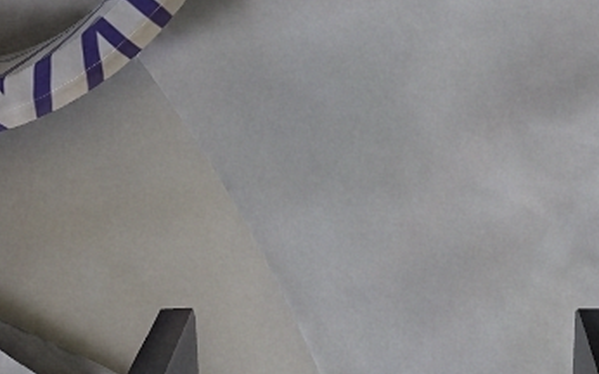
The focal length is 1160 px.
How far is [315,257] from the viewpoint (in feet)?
0.963

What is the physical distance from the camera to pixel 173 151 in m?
0.302

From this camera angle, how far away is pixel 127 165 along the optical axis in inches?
11.92

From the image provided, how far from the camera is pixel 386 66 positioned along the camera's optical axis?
29.7cm

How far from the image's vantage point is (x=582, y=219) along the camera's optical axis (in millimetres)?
287

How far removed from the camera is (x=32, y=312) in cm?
30.1

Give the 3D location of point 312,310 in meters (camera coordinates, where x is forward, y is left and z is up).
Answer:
(0.292, -0.003, -0.031)

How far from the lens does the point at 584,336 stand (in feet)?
0.625

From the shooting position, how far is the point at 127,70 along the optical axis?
1.002 ft

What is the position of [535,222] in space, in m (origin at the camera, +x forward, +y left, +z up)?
(0.288, -0.060, -0.009)

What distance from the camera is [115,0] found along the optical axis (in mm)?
273
